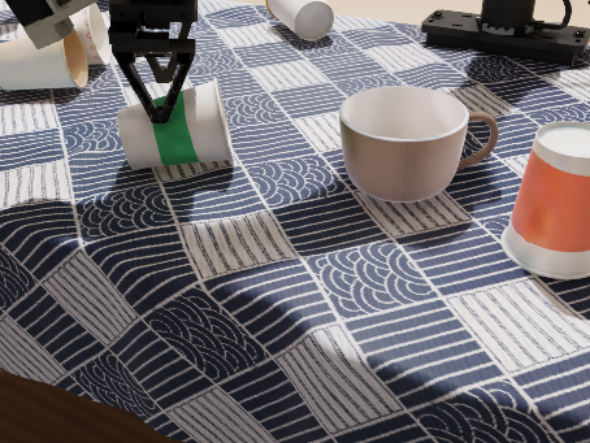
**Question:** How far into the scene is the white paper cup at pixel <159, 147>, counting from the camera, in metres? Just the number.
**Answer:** 0.597

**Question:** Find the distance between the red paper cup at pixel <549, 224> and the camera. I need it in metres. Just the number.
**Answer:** 0.467

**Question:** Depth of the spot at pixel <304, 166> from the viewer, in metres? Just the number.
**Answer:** 0.626

